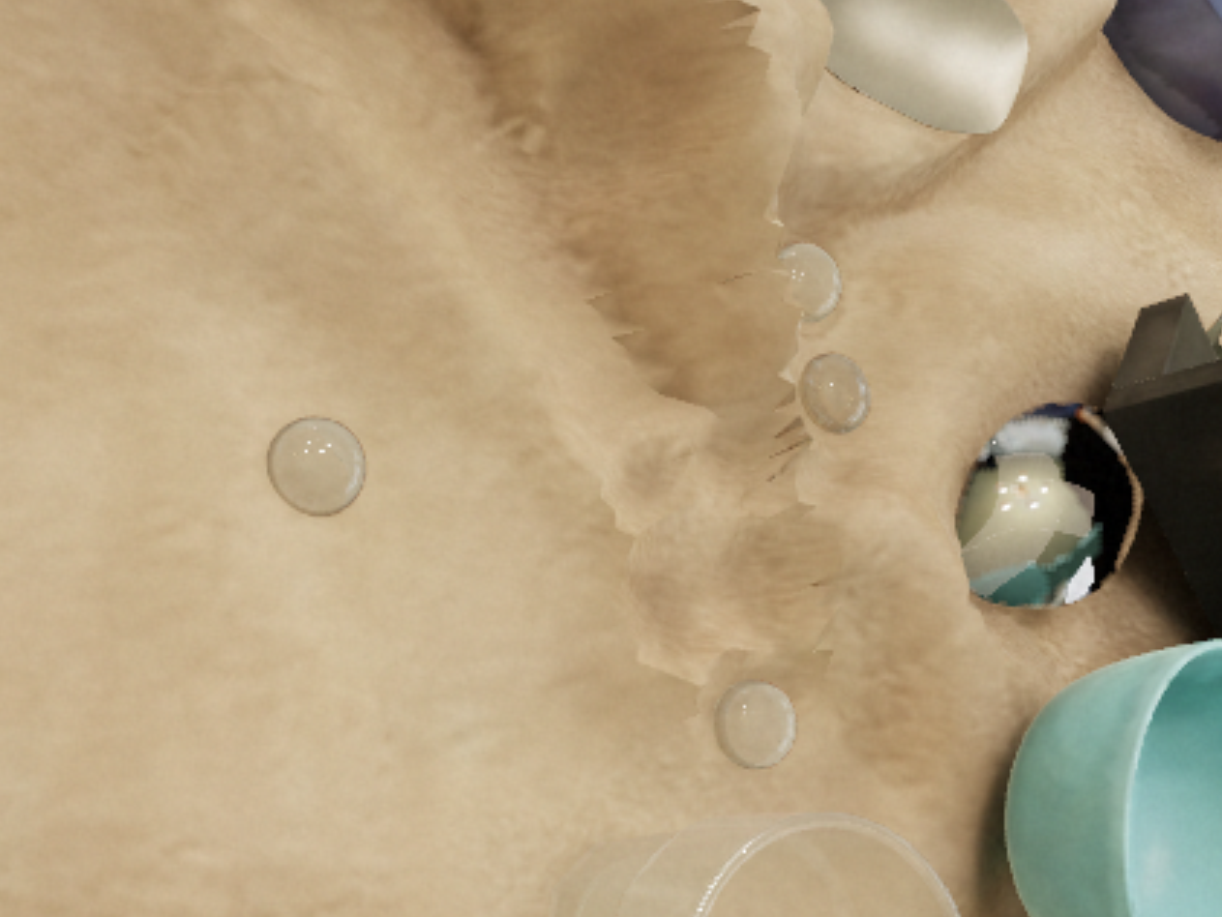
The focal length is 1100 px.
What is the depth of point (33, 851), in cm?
17.6
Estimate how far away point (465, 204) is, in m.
0.22
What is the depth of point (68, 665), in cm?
18.1
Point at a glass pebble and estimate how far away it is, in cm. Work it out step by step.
Position in the image: (332, 471)
Opposite edges: (267, 465), (365, 465)
Span in the image = 365 - 267 = 98 px
True span ≈ 1.7 cm
Depth = focal length · true span / span in the image = 1100 · 1.7 / 98 = 19.1 cm
